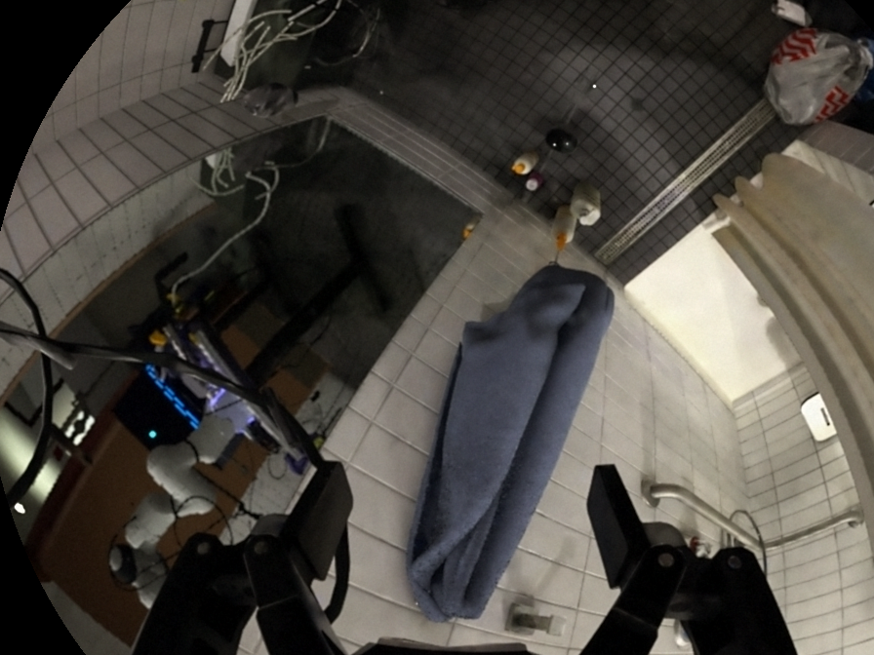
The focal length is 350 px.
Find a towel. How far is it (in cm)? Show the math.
Location: (545, 360)
Endpoints: (438, 420), (556, 463)
Size in pixels = √((556 − 438)² + (463 − 420)²) = 126 px
Physical size ≈ 18.3 cm
Depth = focal length × physical size ÷ size in pixels = 350 × 18.3 ÷ 126 = 50.8 cm
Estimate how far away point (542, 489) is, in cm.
43.5
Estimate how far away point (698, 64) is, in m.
0.67
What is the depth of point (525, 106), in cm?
95.0
